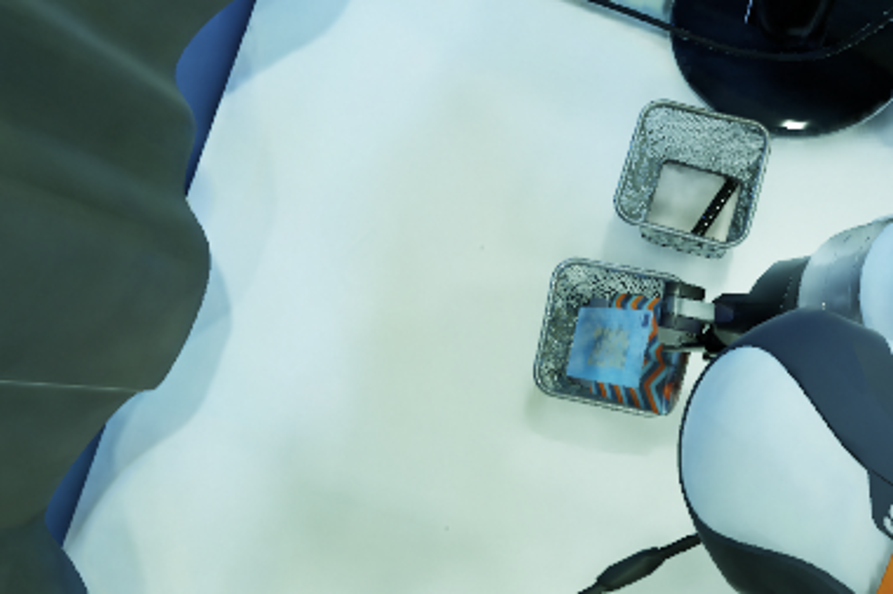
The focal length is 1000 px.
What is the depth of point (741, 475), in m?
0.319
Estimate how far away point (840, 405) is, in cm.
30.1
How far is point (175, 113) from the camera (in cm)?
73.3
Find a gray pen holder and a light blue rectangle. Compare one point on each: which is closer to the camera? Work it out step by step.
Gray pen holder: at (661, 210), depth ≈ 82.4 cm
Light blue rectangle: at (623, 334), depth ≈ 72.4 cm
Depths: 72.4 < 82.4
Closer: light blue rectangle
